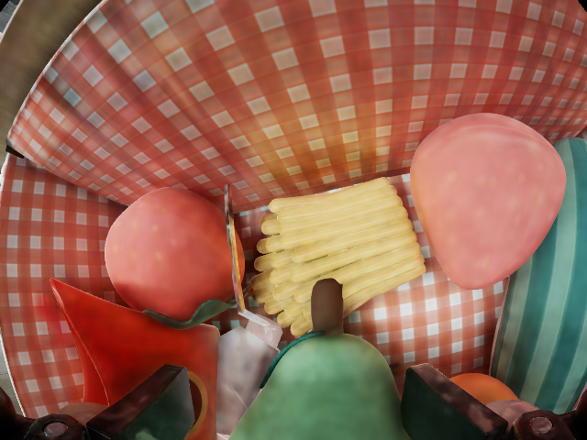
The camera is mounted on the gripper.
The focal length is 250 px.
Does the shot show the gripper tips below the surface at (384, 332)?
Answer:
Yes.
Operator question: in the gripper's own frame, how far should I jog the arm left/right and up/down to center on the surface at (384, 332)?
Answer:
Right 35mm / up 12mm.
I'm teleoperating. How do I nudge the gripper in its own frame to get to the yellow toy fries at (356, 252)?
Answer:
Right 19mm / up 44mm / forward 10mm.
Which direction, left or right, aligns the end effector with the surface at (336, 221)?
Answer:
Right.
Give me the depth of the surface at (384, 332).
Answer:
Approximately 87mm.
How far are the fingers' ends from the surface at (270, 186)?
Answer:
Approximately 74mm.
